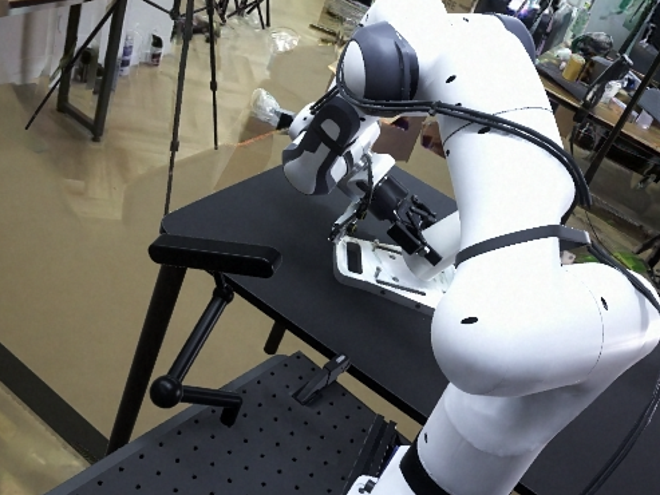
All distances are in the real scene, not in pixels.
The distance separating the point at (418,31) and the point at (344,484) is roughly 0.56 m.
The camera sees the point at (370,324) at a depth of 1.23 m.
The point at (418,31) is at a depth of 0.77 m.
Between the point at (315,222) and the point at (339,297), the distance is 0.22 m.
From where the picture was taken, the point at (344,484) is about 0.94 m away.
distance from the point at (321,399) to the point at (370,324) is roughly 0.21 m
